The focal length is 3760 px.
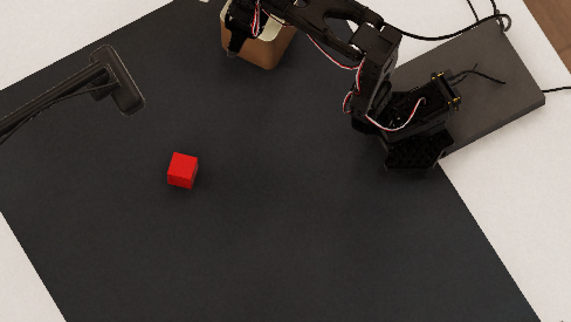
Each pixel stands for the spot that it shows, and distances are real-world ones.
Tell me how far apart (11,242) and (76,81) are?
63.6 centimetres

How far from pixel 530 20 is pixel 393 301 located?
409 mm

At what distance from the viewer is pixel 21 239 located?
4511 mm

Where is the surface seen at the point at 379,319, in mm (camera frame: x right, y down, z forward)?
(112, 188, 4466)

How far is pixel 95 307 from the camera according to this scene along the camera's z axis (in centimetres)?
447.5

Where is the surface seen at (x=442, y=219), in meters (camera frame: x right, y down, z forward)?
(0.189, 0.070, 4.516)

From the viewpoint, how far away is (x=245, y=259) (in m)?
4.498

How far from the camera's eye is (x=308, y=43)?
461.1cm

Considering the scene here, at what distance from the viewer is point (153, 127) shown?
4.569m

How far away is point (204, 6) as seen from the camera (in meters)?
4.633

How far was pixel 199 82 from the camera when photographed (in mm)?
4592

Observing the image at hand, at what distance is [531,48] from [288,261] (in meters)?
0.410

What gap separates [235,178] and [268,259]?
113 mm

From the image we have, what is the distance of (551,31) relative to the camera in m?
5.434

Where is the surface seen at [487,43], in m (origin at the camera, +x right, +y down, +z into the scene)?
(0.246, -0.143, 4.587)

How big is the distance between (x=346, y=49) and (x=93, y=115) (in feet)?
1.334

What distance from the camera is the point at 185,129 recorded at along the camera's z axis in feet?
14.983

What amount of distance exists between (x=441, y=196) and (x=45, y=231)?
0.478m
